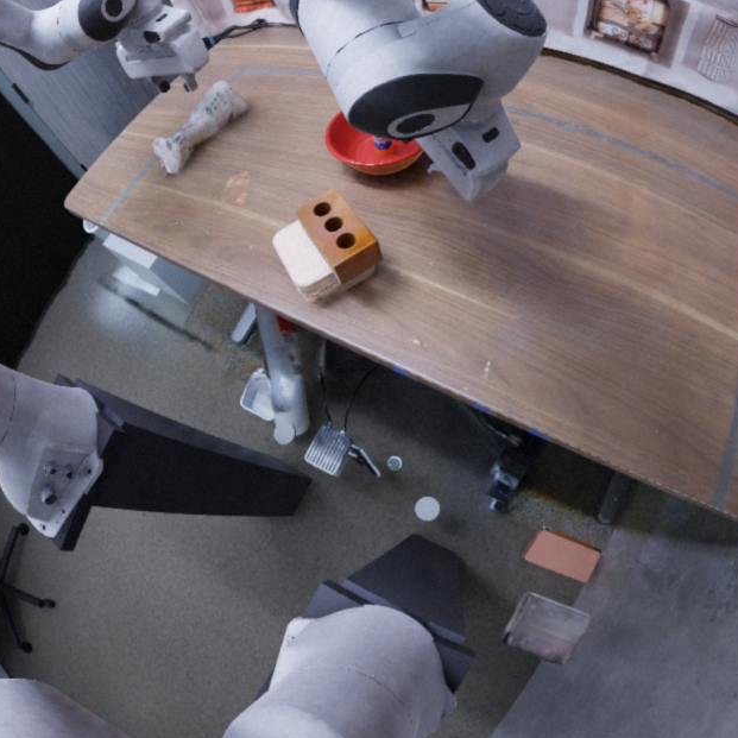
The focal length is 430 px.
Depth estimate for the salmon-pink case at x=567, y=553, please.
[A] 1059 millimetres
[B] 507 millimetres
A
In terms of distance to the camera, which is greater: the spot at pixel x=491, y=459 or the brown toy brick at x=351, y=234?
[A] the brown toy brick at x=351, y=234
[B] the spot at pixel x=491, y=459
B
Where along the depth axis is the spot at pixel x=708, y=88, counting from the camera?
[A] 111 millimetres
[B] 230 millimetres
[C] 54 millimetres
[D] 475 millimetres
D
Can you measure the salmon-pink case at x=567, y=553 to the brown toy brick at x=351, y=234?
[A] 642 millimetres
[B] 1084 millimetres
B
